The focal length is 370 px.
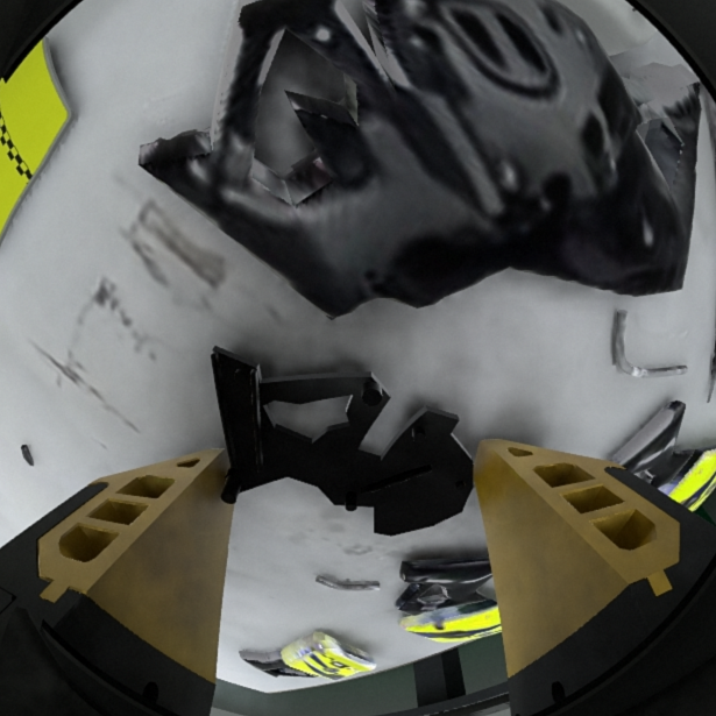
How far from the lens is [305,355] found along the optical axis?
0.082m

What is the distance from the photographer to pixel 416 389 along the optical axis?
0.087 m

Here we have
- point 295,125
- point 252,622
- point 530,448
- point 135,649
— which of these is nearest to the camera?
point 135,649

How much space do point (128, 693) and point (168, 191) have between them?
81 mm

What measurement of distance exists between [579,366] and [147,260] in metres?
0.110

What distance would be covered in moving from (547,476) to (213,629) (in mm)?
90

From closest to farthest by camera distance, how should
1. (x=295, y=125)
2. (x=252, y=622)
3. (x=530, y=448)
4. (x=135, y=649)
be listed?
(x=135, y=649) → (x=295, y=125) → (x=530, y=448) → (x=252, y=622)

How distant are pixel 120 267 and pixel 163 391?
0.034 metres

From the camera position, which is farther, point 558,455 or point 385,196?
point 558,455

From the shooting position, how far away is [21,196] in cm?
5.8

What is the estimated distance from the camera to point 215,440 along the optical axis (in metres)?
0.093

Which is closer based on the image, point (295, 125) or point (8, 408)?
point (295, 125)

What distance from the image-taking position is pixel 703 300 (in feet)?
0.252

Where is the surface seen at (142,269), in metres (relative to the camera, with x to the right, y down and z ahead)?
(-0.049, -0.020, 0.072)

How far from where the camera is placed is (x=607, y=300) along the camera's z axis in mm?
77

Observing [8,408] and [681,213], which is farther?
[8,408]

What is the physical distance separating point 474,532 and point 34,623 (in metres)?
0.128

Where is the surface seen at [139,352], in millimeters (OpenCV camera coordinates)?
(-55, -2, 81)

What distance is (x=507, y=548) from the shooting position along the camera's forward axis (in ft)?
0.239

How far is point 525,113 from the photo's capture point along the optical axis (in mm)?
40

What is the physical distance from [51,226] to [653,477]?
20.5 centimetres

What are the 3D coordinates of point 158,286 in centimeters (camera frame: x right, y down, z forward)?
(-4.5, -1.6, 7.4)

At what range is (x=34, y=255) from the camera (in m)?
0.067
